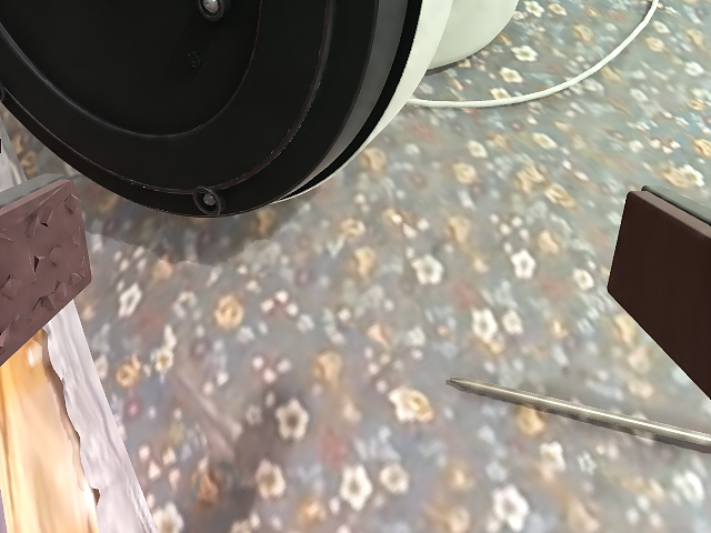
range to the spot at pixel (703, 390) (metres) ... 0.073
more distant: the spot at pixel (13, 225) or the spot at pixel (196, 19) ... spot at pixel (196, 19)
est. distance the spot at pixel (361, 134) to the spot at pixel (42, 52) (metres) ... 0.120
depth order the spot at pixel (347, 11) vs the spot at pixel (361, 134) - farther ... spot at pixel (361, 134)
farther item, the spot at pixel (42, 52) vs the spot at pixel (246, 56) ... spot at pixel (42, 52)
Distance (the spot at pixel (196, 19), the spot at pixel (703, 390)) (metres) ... 0.157
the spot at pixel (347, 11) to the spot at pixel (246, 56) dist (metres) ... 0.037
